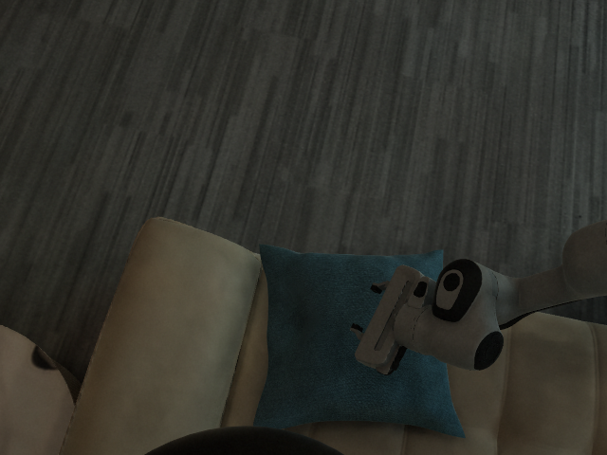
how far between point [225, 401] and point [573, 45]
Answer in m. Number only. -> 1.77
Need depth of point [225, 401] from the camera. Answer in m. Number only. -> 1.44
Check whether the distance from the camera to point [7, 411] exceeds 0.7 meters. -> Yes.
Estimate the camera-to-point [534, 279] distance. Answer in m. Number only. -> 1.15
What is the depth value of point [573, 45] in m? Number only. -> 2.36
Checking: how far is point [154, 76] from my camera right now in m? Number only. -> 2.29
